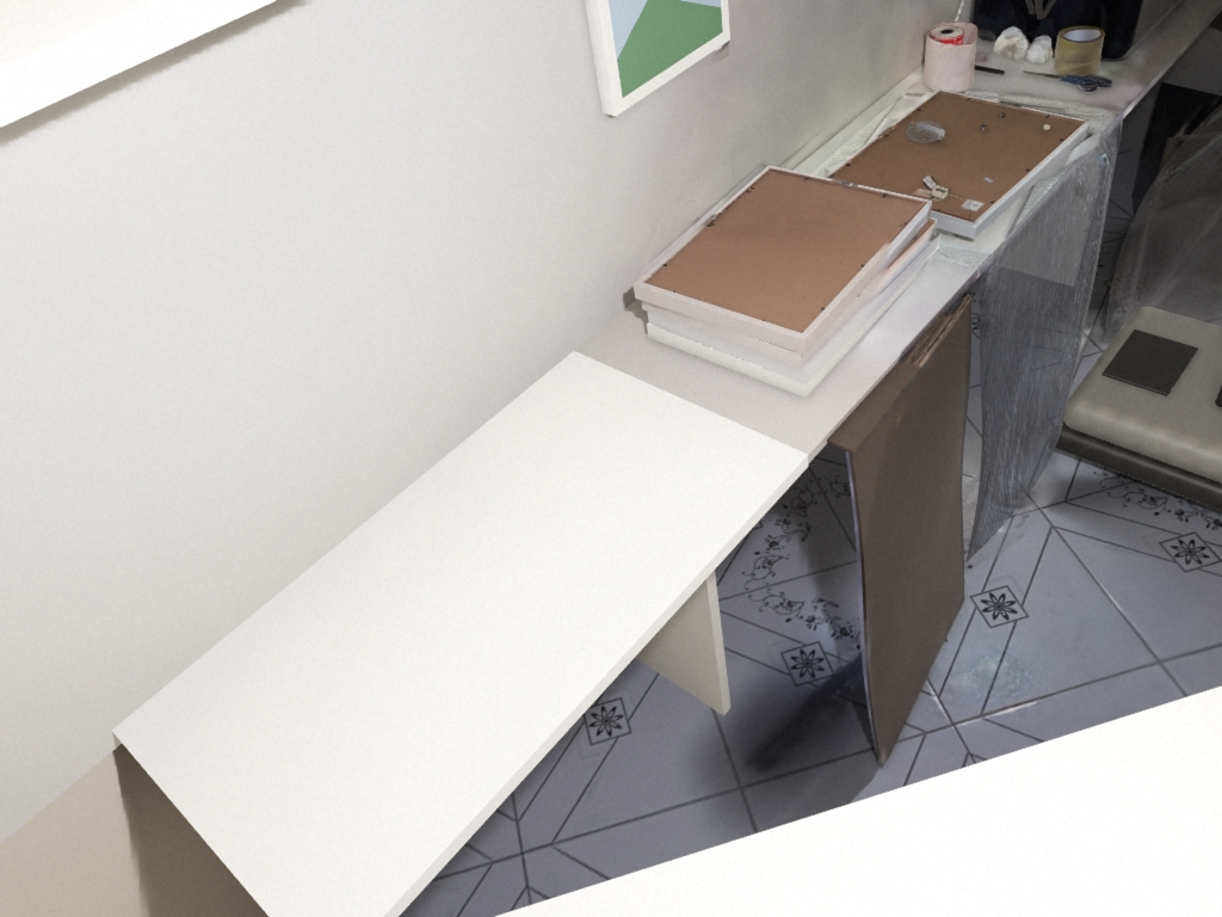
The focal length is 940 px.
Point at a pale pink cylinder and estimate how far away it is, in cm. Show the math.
Location: (955, 59)
Endpoints: (924, 54), (974, 57)
Apparent size = sqrt((974 - 924)^2 + (57 - 54)^2) = 50 px
Actual size ≈ 10.7 cm
Depth = focal length * actual size / apparent size = 940 * 10.7 / 50 = 201.2 cm
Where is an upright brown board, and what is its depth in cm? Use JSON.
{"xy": [930, 389], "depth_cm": 160.2}
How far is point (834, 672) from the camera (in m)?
2.041
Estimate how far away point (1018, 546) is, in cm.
220.2
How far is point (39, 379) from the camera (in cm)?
98.8
